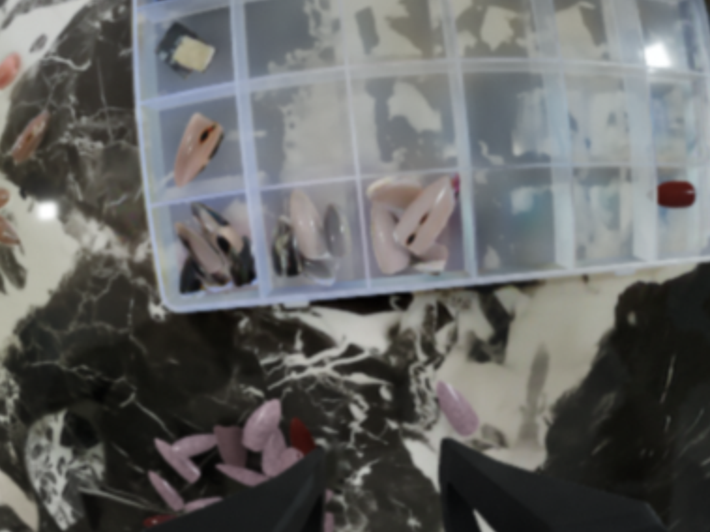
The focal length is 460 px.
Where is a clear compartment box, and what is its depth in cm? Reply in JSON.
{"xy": [566, 147], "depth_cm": 13.0}
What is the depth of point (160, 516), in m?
0.178
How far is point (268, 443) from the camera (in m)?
0.167
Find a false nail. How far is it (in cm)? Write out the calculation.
Position in the image: (311, 223)
Opposite edges: (296, 189), (318, 256)
Size in the image = sqrt((318 - 296)**2 + (256 - 189)**2) = 71 px
True size ~ 2.3 cm
Distance from the camera = focal length * true size / size in the image = 460 * 2.3 / 71 = 14.9 cm
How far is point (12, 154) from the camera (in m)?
0.140
